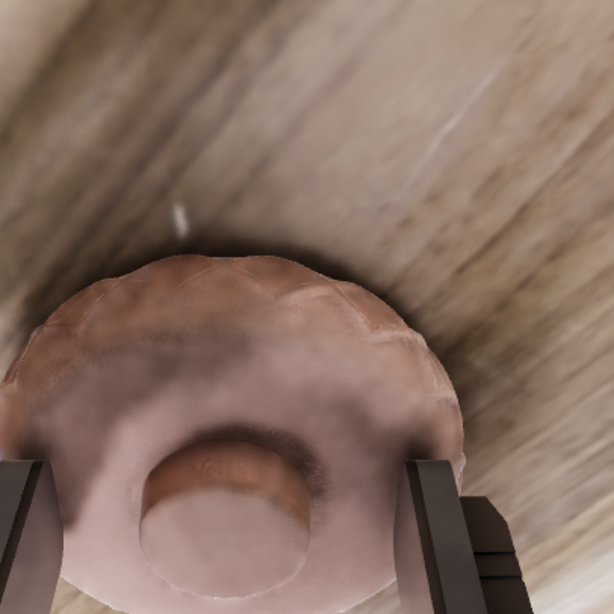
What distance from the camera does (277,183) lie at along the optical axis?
13.5cm

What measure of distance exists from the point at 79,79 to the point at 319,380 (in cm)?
5.3

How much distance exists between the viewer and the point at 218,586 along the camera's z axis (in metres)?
0.145

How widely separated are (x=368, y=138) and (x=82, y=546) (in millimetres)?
80

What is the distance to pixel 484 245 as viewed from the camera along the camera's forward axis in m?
0.142

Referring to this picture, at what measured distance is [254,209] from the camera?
0.137m

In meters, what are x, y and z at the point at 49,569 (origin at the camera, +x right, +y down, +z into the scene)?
(-0.039, 0.039, 0.140)

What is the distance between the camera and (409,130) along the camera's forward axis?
0.430 feet

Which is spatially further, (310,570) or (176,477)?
(310,570)

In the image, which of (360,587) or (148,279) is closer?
(148,279)

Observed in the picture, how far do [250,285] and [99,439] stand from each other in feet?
0.110

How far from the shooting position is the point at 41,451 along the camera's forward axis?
140 mm

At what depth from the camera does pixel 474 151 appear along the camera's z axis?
5.24 inches

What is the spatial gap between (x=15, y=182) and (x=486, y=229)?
0.069m

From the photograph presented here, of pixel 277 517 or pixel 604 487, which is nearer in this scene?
pixel 277 517

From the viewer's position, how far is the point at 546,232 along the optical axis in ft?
0.463

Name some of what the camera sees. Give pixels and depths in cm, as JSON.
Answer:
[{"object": "pink ring", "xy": [226, 375], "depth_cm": 13.3}]

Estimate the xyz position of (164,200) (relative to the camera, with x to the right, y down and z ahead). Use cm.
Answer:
(-2.1, -1.5, 13.6)
